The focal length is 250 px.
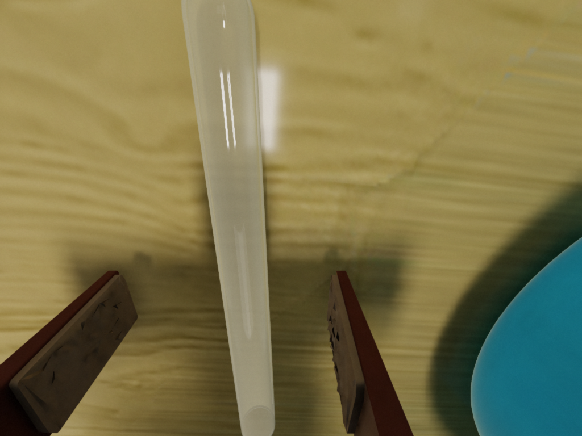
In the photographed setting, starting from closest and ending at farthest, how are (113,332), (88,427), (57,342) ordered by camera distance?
(57,342), (113,332), (88,427)

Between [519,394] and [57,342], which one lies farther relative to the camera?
[519,394]

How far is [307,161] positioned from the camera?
0.314ft

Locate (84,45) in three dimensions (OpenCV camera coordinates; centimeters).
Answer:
(-6.5, -5.5, 7.8)

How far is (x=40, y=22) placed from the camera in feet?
0.248

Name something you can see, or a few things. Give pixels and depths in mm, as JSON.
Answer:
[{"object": "clear test tube", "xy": [231, 38], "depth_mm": 64}]

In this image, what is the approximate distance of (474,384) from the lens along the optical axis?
13.1cm

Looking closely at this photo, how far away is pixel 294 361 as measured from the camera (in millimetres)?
138

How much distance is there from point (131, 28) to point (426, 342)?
189mm

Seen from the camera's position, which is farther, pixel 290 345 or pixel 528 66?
pixel 290 345

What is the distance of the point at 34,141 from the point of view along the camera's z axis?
0.289 ft

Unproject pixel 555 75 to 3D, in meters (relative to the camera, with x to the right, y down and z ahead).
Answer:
(0.094, -0.051, 0.088)

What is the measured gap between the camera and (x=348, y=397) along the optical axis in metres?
0.061

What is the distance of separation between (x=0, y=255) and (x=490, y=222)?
21.1 centimetres

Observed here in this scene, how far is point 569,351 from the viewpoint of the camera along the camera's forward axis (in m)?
0.090

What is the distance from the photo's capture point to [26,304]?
0.115 m

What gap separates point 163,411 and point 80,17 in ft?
0.633
